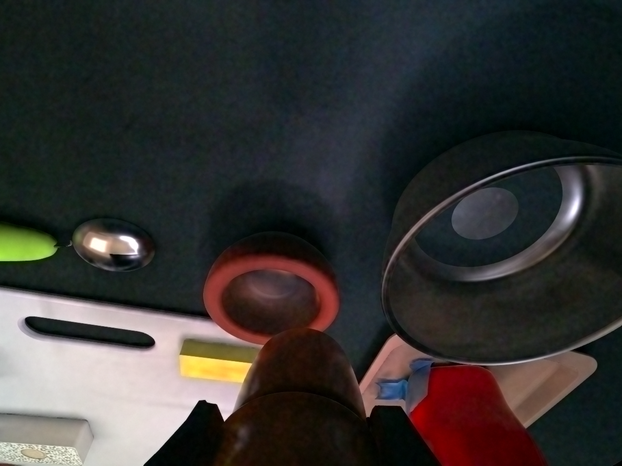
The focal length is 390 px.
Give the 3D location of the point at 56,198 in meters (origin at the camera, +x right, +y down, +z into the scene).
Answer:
(-0.126, -0.017, 0.195)

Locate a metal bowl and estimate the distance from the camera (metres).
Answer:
(580, 268), 0.196 metres

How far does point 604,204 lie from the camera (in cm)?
17.9

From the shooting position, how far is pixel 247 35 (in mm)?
148

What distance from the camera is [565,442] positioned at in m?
0.361

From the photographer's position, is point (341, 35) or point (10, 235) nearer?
point (341, 35)

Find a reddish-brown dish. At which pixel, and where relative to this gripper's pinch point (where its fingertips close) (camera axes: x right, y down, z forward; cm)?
(269, 301), offset (-2.0, -0.8, 12.0)

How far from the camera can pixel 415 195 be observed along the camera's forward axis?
16.0 centimetres

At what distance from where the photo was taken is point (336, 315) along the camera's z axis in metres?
0.250

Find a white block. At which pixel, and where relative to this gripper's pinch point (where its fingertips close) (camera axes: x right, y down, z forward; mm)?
(48,447), offset (-203, 123, 207)

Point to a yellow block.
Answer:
[227,365]

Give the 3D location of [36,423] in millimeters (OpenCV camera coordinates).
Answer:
(-222, 154, 318)

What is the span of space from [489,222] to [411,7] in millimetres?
112

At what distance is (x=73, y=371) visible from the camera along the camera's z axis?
11.05 inches

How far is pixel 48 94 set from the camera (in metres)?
0.162

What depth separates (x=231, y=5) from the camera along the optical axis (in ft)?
0.464

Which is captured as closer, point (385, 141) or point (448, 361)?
point (385, 141)

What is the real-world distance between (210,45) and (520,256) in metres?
0.188

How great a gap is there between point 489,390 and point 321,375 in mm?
202

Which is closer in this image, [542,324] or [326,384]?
[326,384]

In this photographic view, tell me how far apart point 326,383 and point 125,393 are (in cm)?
26.3
